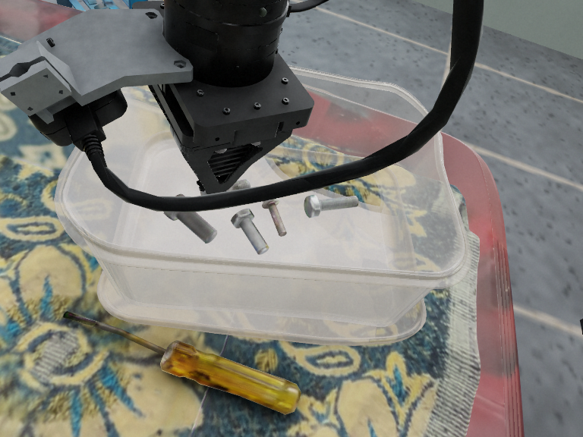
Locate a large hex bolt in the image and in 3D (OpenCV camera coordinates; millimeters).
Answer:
(190, 220), at (-71, 1, 291)

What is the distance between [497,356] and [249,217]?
209 millimetres

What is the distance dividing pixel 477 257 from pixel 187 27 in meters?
0.273

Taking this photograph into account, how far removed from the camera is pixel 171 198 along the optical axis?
16.4 cm

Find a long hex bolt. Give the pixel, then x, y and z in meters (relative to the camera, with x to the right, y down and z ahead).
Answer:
(338, 203), at (0.038, -0.012, 0.330)

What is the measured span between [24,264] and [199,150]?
5.98 inches

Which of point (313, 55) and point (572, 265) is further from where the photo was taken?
point (313, 55)

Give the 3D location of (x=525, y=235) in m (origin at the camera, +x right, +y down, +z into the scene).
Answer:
(0.829, 0.060, 1.471)

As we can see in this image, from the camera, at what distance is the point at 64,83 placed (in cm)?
16.6

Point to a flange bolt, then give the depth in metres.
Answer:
(272,204), 0.318 metres

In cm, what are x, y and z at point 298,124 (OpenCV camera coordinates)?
(0.4, -4.9, 21.8)

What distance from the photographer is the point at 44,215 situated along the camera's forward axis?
0.294 m

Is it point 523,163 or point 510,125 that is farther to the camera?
point 510,125

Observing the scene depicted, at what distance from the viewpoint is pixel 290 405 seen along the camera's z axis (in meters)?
0.233

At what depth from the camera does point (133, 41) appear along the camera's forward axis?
0.640 ft

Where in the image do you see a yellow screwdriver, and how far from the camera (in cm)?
(228, 377), 23.4 cm

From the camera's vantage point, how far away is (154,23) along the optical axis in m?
0.207

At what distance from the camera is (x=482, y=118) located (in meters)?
1.871

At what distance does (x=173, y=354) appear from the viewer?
0.235 metres

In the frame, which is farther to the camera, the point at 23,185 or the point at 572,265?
the point at 572,265

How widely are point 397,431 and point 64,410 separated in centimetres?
18.9
